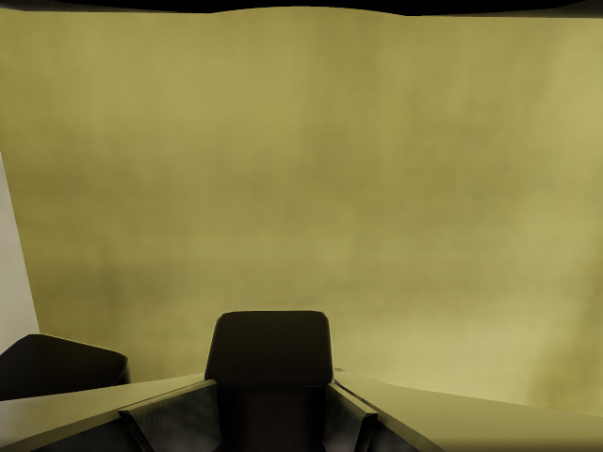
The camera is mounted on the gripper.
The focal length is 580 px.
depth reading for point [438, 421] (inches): 1.6
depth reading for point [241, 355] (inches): 3.2
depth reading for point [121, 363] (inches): 3.1
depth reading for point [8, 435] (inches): 1.3
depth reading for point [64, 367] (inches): 3.1
